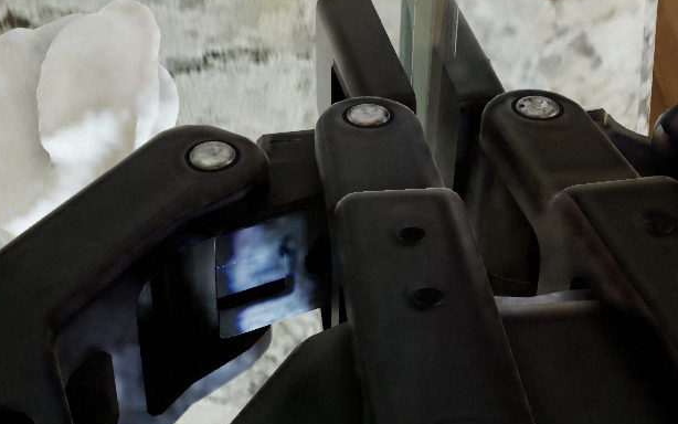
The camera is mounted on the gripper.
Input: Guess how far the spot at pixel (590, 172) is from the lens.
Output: approximately 4.6 in
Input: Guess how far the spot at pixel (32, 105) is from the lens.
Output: approximately 7.4 in
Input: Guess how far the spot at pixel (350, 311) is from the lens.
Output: approximately 3.7 in
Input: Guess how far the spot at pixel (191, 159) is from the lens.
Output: approximately 4.6 in
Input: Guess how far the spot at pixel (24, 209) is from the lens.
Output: approximately 7.1 in
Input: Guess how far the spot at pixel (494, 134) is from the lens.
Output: approximately 4.9 in
